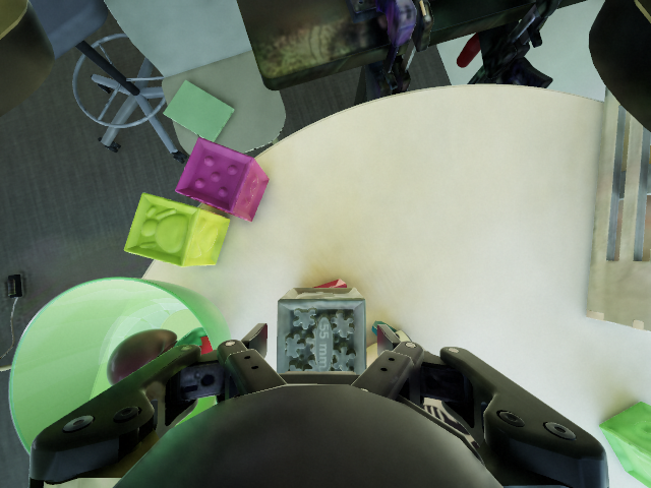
In this image, the depth of the magenta block at (226, 171) is roughly 8 in.
Looking at the yellow-green block at (163, 219) and the green rectangular slab at (196, 119), the one further back is the green rectangular slab.
With the point at (415, 160) set to zero depth, the swivel chair at (64, 18) sits at 19 in.
